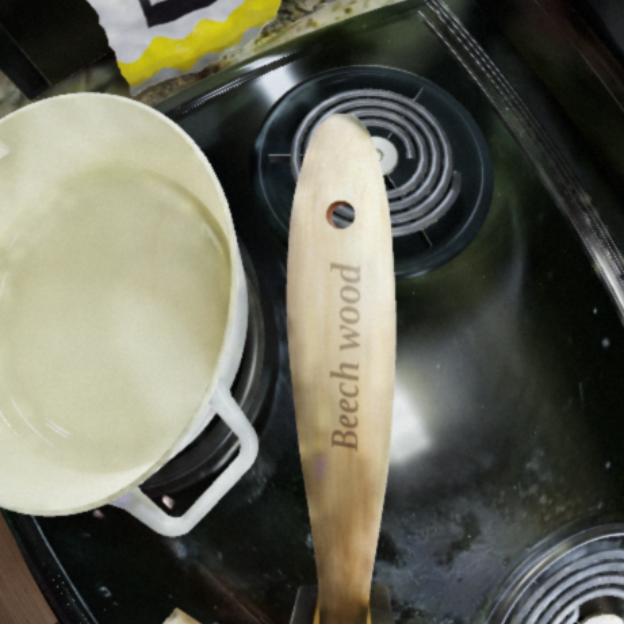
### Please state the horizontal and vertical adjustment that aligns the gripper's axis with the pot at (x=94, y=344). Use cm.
left: 17.3 and up: 9.7

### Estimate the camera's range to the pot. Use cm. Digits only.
31.0

